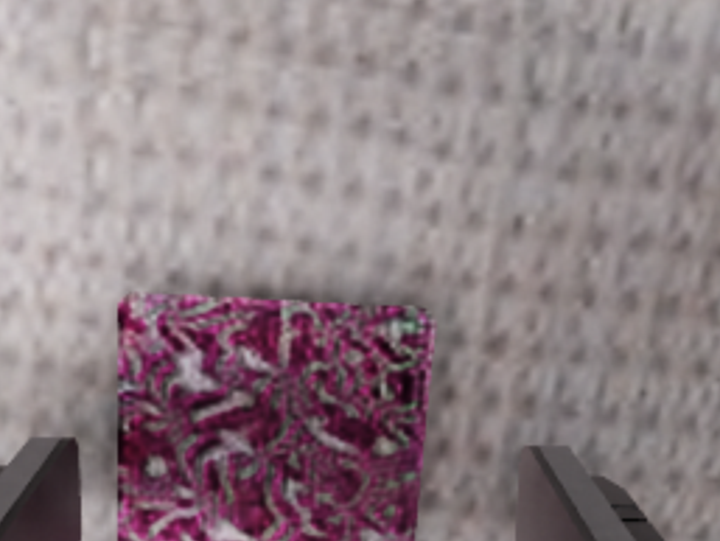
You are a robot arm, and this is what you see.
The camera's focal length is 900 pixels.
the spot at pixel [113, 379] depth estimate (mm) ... 166
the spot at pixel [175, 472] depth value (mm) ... 167
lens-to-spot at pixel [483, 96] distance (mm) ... 158
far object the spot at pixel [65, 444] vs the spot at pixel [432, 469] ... spot at pixel [432, 469]
